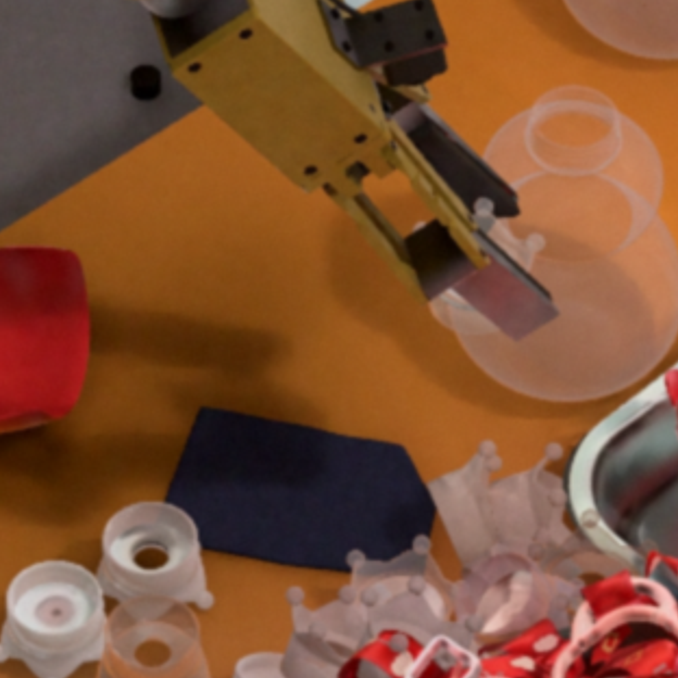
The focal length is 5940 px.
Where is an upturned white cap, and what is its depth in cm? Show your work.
Pixel: (118, 533)
Edge pixels: (102, 550), (199, 556)
Size in the image = √((199 − 102)² + (556 − 550)²) = 97 px
Real size ≈ 3.9 cm
Distance = focal length × real size ÷ size in the image = 5940 × 3.9 ÷ 97 = 238.8 cm
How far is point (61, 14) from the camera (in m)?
3.020
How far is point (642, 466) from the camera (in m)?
2.479
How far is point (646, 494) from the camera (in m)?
2.480
